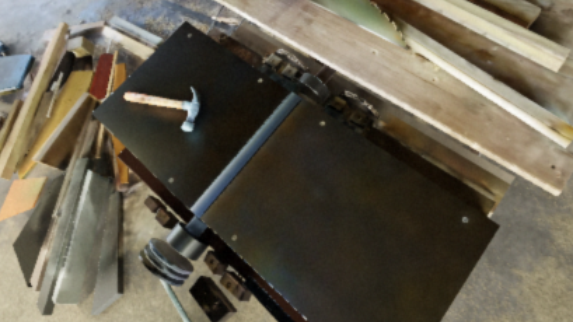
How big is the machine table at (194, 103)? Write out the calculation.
Physical size ≈ 40.2 cm
Edge pixels: (140, 161), (239, 57)
Size in the image = √((239 - 140)² + (161 - 57)²) = 144 px
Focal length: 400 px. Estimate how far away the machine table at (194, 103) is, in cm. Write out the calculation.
Depth = focal length · physical size / size in the image = 400 · 40.2 / 144 = 111.7 cm
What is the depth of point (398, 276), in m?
0.846
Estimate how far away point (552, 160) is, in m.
0.878
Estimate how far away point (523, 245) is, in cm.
158.0
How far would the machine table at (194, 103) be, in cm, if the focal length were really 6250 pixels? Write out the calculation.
Depth = focal length · physical size / size in the image = 6250 · 40.2 / 144 = 1744.8 cm
